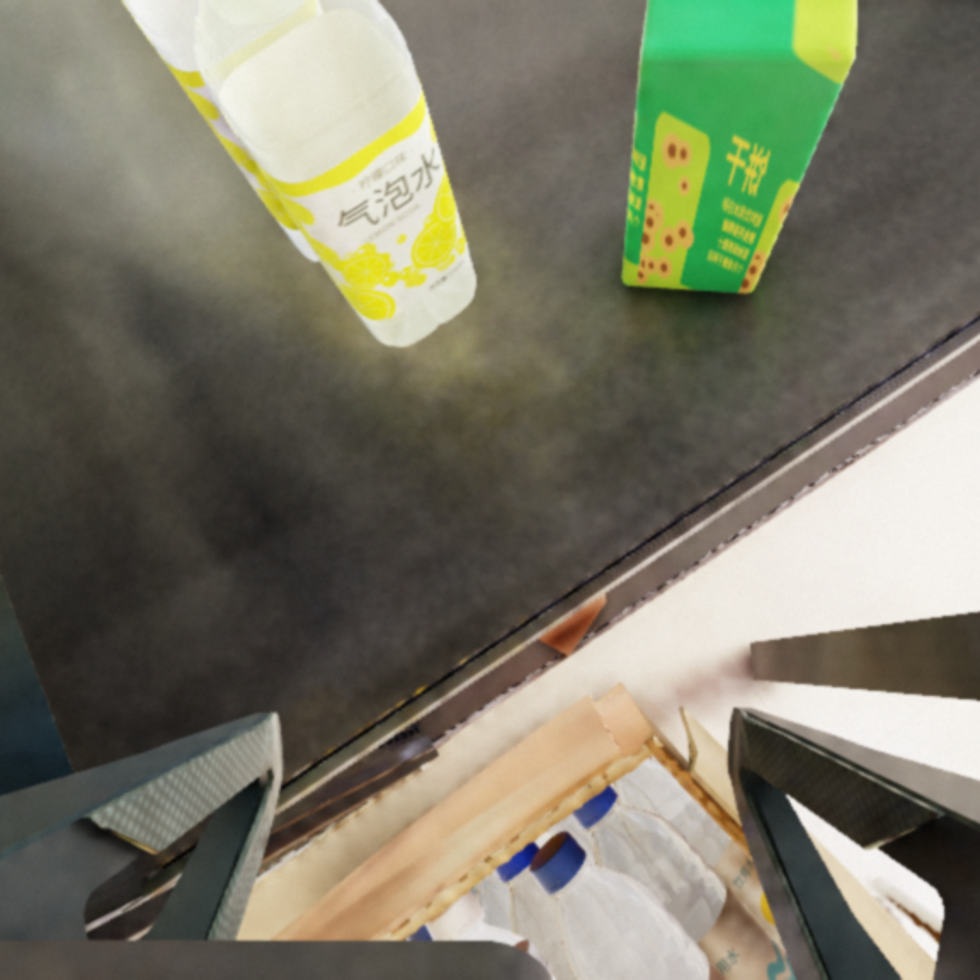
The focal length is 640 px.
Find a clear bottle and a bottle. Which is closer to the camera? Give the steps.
Clear bottle: pixel (604, 914), depth ≈ 34.6 cm
Bottle: pixel (349, 125), depth ≈ 17.6 cm
Comparison: 17.6 < 34.6
Answer: bottle
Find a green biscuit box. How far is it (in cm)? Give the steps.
Position in the image: (715, 152)
Edges: (633, 134), (814, 149)
Size in pixels = √((814 − 633)² + (149 − 134)²) = 182 px
Physical size ≈ 5.4 cm
Depth = focal length × physical size / size in pixels = 640 × 5.4 / 182 = 19.0 cm
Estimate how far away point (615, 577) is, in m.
0.248
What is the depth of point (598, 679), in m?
0.763
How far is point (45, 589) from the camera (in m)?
0.278
